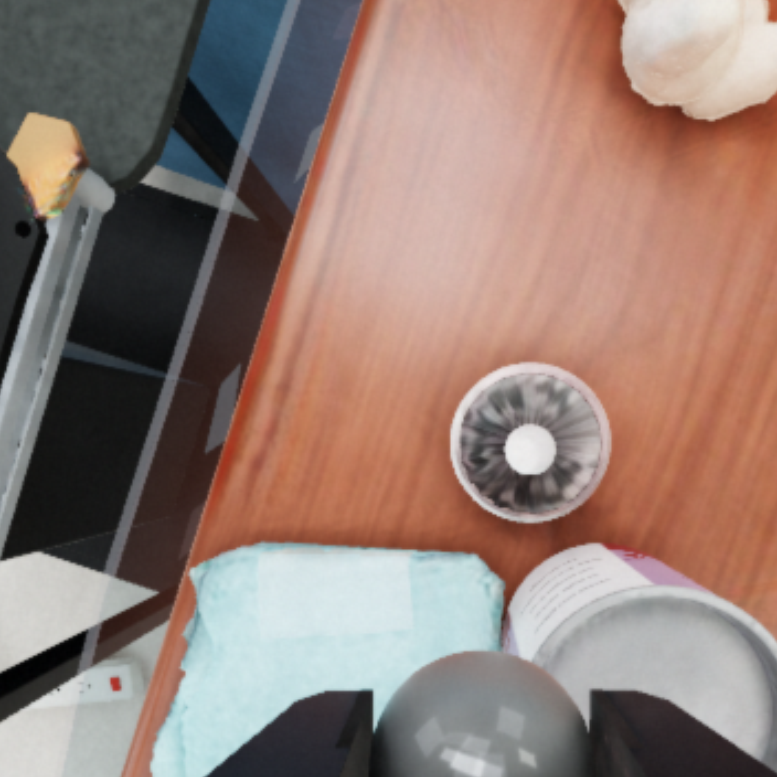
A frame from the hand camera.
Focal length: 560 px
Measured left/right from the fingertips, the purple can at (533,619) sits 1.6 cm right.
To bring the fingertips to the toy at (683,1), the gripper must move 5.1 cm right, 15.8 cm up and 5.0 cm forward.
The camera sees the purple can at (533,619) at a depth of 14.6 cm.
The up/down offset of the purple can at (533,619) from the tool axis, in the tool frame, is 0.4 cm up.
